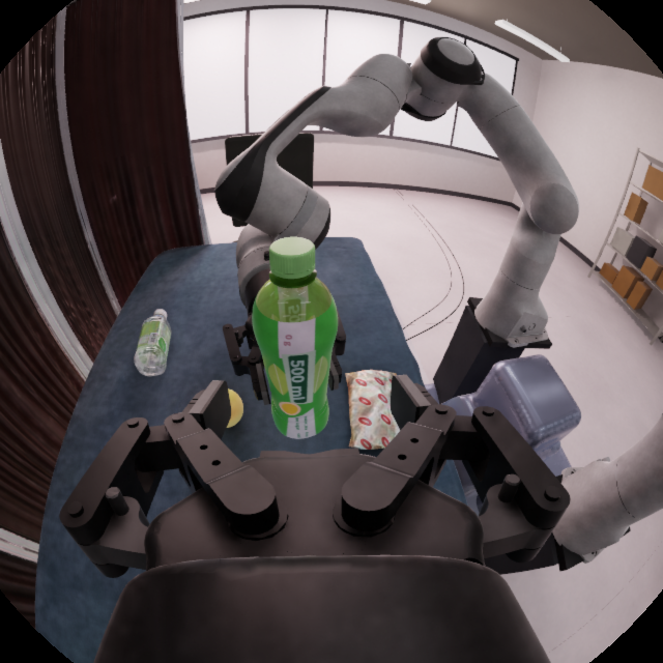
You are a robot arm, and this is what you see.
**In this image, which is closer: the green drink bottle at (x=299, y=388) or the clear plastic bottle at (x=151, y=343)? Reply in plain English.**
Measured from the camera, the closer of the green drink bottle at (x=299, y=388) and the clear plastic bottle at (x=151, y=343) is the green drink bottle.

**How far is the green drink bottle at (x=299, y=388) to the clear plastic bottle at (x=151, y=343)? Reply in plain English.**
Going straight from the green drink bottle at (x=299, y=388) to the clear plastic bottle at (x=151, y=343) covers 39.6 centimeters.

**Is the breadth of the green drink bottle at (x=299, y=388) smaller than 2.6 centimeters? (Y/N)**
N.

